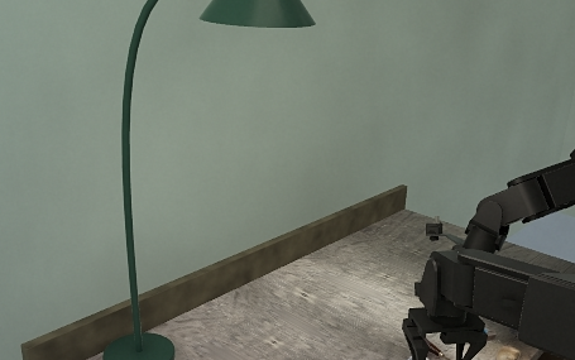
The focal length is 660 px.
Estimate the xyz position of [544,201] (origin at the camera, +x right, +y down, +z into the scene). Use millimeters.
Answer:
(437, 36, 1092)

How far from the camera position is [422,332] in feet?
3.081

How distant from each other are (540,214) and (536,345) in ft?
1.350

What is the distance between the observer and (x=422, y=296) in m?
0.969

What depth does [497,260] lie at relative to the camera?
0.845 meters

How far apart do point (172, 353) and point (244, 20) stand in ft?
1.968

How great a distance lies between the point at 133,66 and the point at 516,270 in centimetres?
59.4

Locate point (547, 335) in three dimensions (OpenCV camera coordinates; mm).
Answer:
(294, 175, 715)

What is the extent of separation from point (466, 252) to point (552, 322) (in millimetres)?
196

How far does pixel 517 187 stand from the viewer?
1096 millimetres

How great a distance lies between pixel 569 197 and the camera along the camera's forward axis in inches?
42.92

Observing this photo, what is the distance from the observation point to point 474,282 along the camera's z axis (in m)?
0.852

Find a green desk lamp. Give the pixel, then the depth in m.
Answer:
(257, 0), 0.805 m

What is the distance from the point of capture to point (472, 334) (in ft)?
3.142

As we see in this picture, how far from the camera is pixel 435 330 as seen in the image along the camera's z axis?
3.080ft
